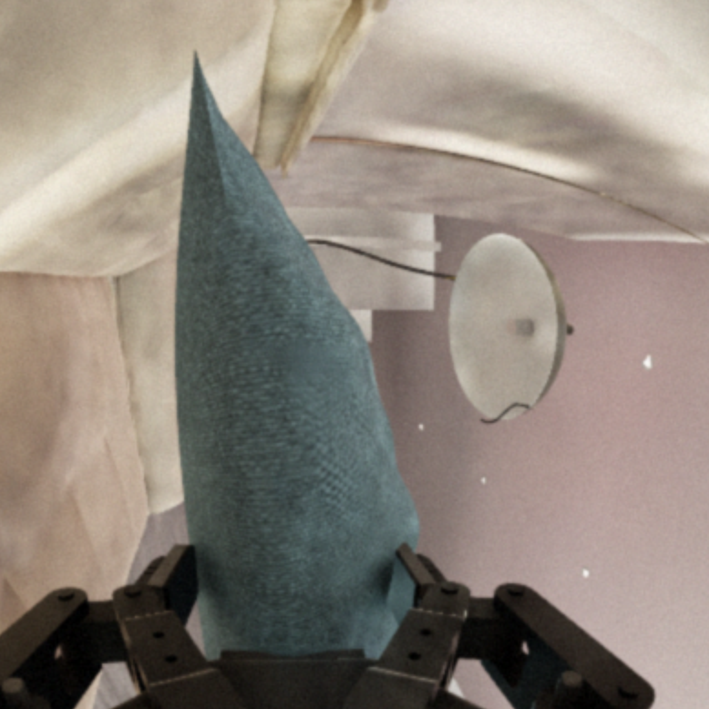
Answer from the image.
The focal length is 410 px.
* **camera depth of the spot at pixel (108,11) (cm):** 11.3
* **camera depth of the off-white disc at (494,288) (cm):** 95.9
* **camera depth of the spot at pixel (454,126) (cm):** 100.4
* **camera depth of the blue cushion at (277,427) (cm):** 9.3
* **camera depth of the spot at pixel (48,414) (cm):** 38.1
